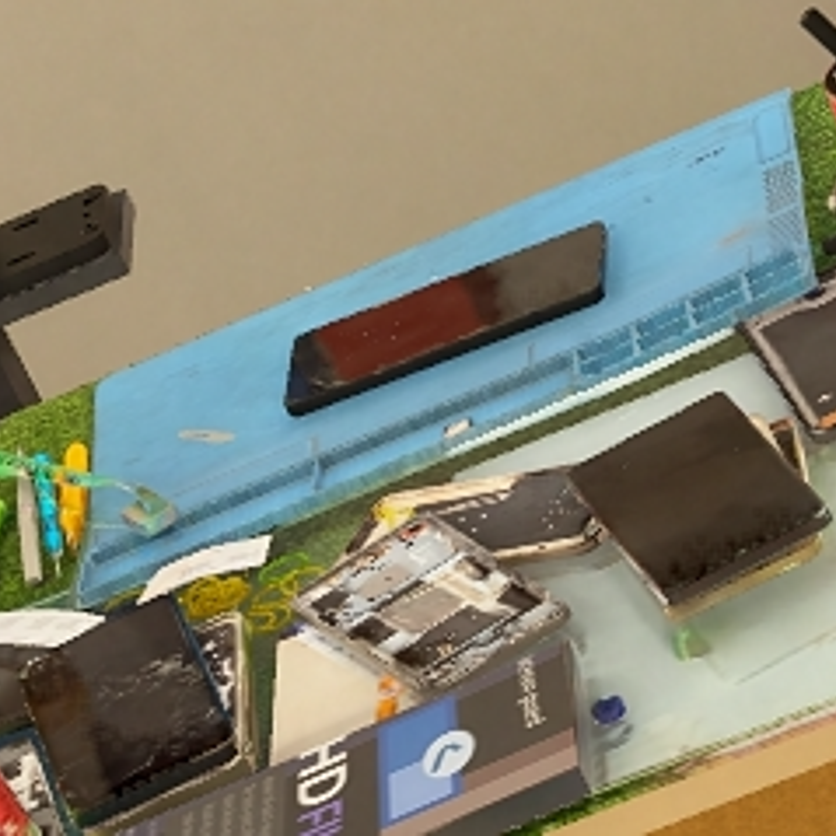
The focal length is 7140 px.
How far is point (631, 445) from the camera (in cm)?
302.5
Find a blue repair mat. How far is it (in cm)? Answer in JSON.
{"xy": [669, 211], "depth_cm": 329.9}
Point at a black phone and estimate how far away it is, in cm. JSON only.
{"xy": [365, 334], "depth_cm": 330.3}
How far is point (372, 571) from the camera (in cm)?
306.1
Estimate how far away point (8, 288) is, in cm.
352.0
